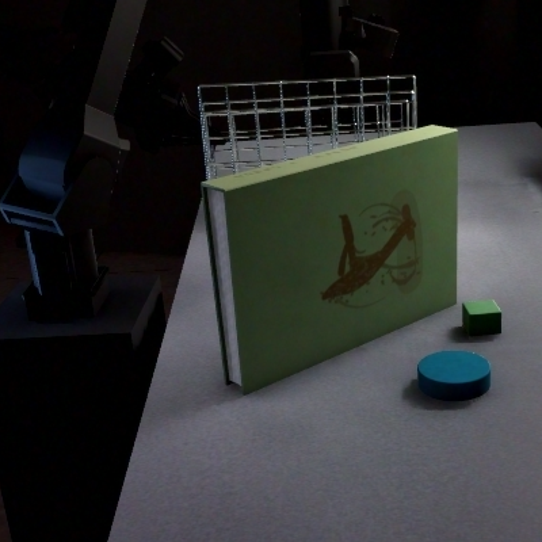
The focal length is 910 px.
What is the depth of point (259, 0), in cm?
280.2
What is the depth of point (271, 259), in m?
0.655
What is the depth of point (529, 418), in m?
0.624
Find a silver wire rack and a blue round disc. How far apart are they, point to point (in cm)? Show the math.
Silver wire rack: pixel (209, 155), depth ≈ 107.2 cm
Blue round disc: pixel (445, 384), depth ≈ 64.5 cm
Gap across the image ≈ 32.2 cm
Depth gap = 107.2 - 64.5 = 42.7 cm
Total distance = sqrt(gap across the image^2 + depth gap^2) = sqrt(32.2^2 + 42.7^2) = 53.5 cm
